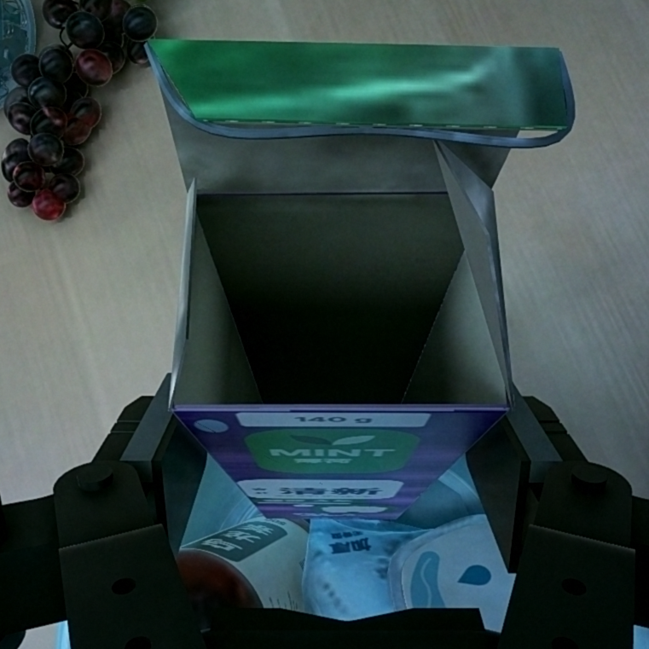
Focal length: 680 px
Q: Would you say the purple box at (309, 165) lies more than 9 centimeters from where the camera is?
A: yes
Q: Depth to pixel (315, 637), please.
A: 0.075 meters
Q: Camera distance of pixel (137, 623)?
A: 0.069 meters
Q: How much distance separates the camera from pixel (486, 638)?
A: 0.075 meters
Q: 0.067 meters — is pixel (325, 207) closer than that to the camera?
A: no
